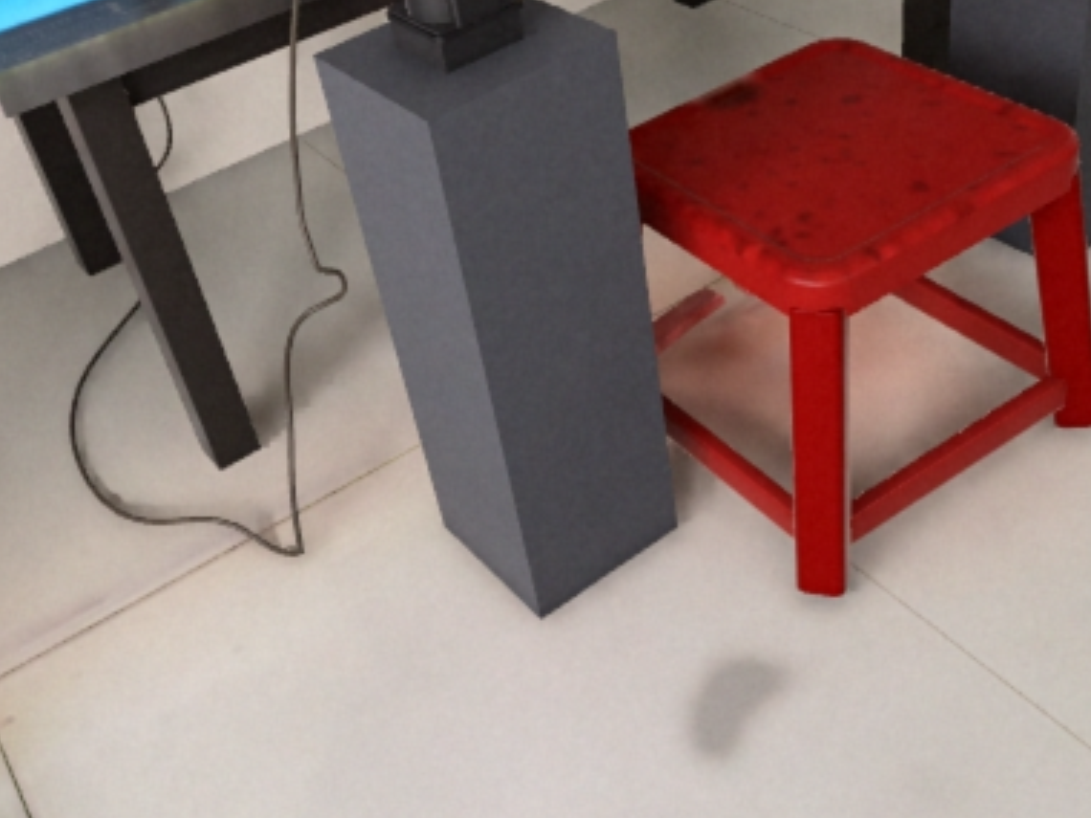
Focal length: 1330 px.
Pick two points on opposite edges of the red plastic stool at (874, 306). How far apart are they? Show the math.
True size ~ 39.6 cm
Edges: (841, 37), (900, 513)
Size in pixels = sqrt((900 - 841)**2 + (513 - 37)**2) = 480 px
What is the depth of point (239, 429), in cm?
122.5
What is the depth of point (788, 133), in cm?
102.1
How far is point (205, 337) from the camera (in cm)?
116.0
